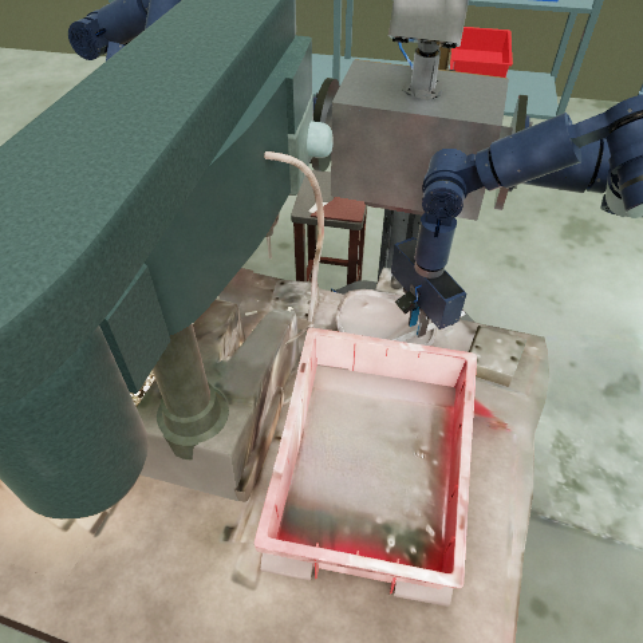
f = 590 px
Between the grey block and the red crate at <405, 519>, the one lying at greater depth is the grey block.
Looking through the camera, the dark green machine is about 41.7 centimeters away.
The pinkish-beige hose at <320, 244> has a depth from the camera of 94.4 centimeters.
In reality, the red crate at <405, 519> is 29.9 centimeters wide.
